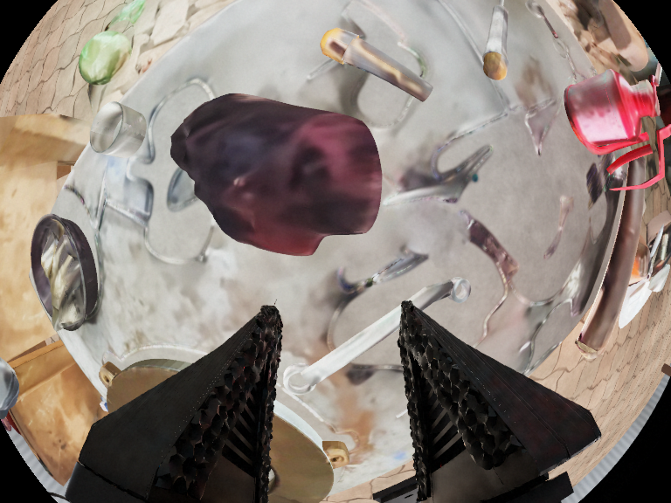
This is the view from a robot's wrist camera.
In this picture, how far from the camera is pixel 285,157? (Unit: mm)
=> 170 mm
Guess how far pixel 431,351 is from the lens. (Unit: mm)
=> 65 mm
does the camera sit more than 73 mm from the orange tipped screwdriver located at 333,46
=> Yep
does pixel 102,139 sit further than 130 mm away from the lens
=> Yep
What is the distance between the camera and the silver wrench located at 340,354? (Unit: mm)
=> 202 mm
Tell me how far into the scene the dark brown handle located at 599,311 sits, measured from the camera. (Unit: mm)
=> 208 mm
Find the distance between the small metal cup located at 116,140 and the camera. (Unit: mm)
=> 150 mm
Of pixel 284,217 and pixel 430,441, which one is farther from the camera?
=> Pixel 284,217
